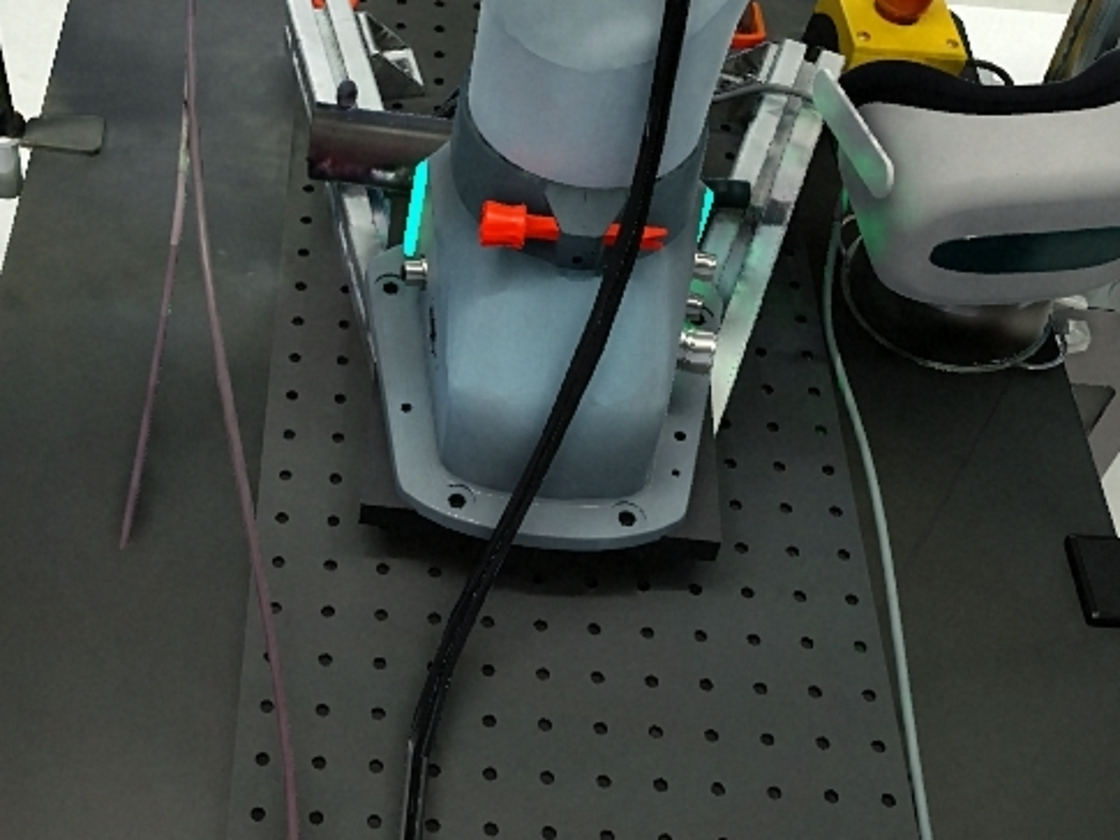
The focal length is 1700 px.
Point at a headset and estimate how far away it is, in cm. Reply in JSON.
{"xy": [977, 178], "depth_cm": 84.1}
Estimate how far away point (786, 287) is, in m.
0.961
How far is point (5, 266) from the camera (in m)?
0.959
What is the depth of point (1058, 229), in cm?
85.9
